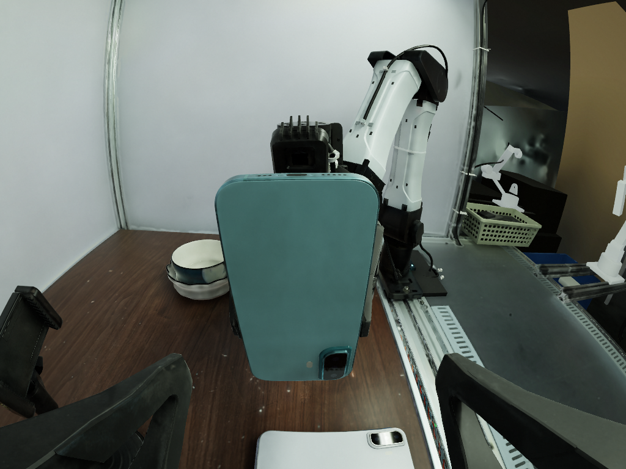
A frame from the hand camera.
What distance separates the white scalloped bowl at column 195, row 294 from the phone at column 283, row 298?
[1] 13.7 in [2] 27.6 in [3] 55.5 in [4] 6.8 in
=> 1
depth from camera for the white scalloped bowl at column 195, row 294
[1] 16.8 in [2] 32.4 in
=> 1
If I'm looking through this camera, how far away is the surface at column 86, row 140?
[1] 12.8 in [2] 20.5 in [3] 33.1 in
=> 2
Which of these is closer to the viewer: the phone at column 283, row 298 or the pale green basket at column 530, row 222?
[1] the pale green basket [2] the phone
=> 2
